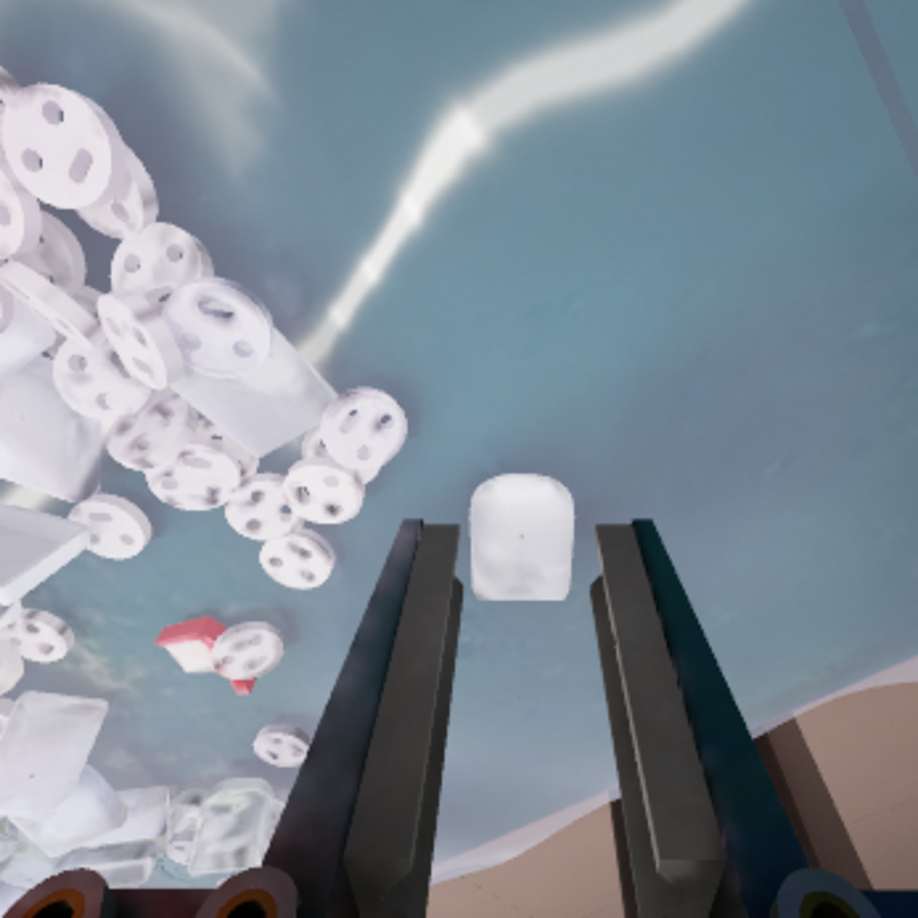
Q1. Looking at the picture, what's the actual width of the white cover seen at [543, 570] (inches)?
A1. Best guess: 0.9 inches.

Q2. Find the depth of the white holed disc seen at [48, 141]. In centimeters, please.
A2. Around 8.8 centimeters.

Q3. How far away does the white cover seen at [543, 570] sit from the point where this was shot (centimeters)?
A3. About 12.5 centimeters.

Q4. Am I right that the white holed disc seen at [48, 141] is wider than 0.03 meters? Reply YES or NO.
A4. NO

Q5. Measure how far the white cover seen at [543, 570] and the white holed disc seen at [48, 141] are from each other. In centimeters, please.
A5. Looks like 11.5 centimeters.

